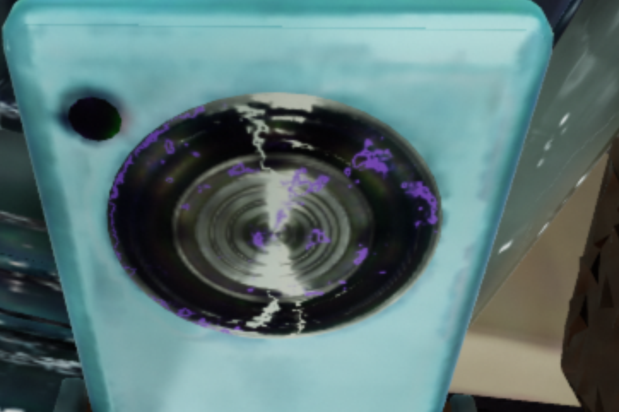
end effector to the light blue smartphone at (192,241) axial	0.016 metres
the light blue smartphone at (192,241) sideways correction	Left by 0.007 metres
